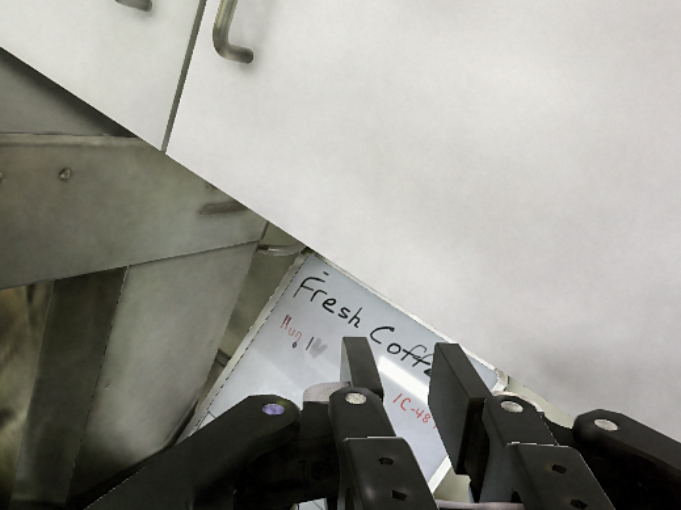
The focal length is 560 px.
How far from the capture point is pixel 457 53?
262mm

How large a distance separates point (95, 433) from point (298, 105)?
0.40 m

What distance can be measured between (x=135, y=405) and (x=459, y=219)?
433 millimetres

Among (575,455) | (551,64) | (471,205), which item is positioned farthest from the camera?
(471,205)

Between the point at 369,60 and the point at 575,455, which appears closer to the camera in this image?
the point at 575,455

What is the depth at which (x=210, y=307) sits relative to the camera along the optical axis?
0.58 m

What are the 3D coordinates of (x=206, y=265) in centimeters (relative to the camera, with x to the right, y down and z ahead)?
(-12.9, 1.1, 53.6)

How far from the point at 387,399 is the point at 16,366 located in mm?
373

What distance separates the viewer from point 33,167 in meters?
0.33

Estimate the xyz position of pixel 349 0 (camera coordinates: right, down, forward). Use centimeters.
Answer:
(0.4, -12.1, 28.2)

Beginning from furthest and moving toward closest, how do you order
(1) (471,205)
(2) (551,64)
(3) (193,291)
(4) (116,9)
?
(3) (193,291)
(4) (116,9)
(1) (471,205)
(2) (551,64)

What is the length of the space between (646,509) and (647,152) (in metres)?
0.16

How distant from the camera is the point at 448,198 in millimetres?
273

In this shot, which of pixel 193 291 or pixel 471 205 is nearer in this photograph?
pixel 471 205

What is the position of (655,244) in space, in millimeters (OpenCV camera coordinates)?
(127, -3, 236)

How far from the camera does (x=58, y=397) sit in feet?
1.60

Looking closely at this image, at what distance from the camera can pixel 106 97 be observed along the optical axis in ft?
1.21

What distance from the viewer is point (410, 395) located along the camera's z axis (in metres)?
0.61

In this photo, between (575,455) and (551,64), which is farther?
(551,64)

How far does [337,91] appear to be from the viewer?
11.49 inches

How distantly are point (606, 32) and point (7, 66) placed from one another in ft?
1.27

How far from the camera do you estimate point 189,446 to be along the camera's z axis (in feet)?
0.33
